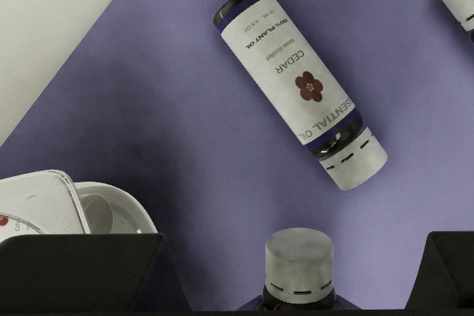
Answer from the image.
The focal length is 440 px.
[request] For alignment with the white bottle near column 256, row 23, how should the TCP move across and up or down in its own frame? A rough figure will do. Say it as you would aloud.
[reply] One centimetre left and nine centimetres up
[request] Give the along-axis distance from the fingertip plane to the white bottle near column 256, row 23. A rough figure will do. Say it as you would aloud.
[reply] Four centimetres
